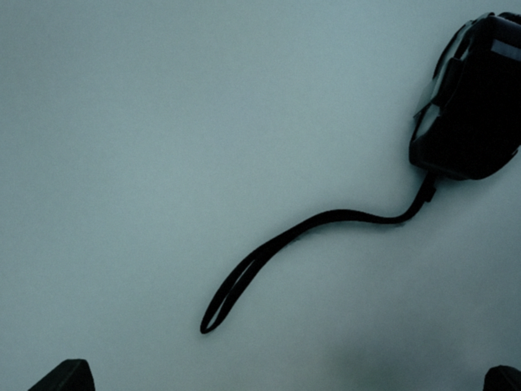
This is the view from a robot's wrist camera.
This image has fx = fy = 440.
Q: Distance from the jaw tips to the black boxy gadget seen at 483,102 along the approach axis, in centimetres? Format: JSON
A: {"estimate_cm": 14.1}
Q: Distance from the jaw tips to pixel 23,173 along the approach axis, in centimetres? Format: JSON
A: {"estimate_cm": 18.6}
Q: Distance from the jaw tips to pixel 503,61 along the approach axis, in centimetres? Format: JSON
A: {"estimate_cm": 14.9}
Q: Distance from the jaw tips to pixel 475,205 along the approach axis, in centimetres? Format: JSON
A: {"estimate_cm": 17.9}
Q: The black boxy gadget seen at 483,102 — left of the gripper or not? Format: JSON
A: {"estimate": false}
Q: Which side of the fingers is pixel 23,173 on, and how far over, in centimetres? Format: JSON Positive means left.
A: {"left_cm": 16.7}
